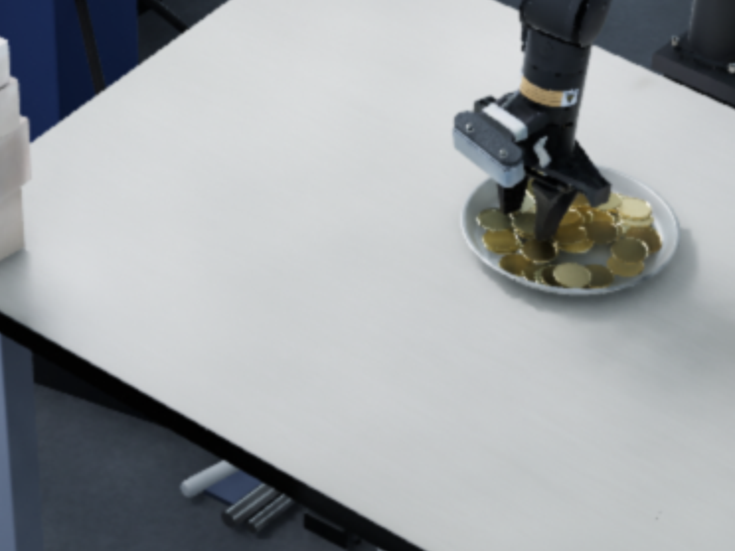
Work out how far the gray plate located at (485, 198) is from the camera's viewpoint. 7.5ft
distance camera pixel (508, 494) 6.5ft
How far does pixel (378, 6) lie from the point of view of this shot? 8.4ft
Quick one: depth of pixel (647, 433)? 6.7ft
Depth to pixel (76, 125), please. 7.8ft
